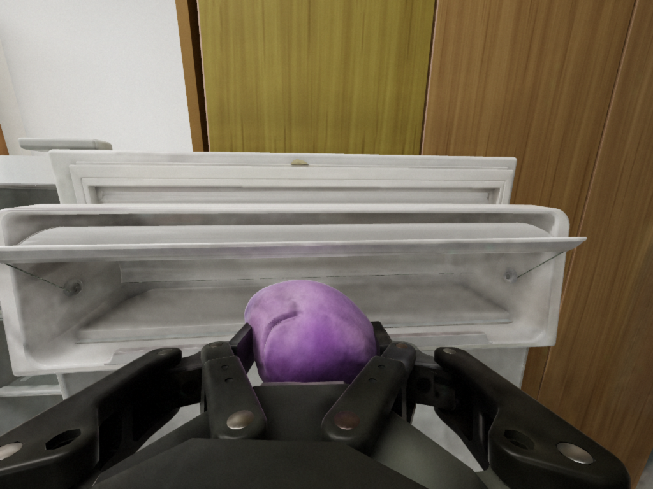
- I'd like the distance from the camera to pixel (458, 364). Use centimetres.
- From the lens, pixel (458, 364) is about 8.9 centimetres away.
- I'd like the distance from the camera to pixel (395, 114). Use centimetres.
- From the lens, pixel (395, 114) is about 39.3 centimetres away.
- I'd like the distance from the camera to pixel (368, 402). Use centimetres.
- From the lens, pixel (368, 402) is about 6.2 centimetres away.
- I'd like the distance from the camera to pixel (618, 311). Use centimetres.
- From the lens, pixel (618, 311) is about 50.4 centimetres away.
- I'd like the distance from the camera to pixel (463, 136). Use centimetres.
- From the lens, pixel (463, 136) is about 40.6 centimetres away.
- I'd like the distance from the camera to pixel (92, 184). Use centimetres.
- From the lens, pixel (92, 184) is about 24.1 centimetres away.
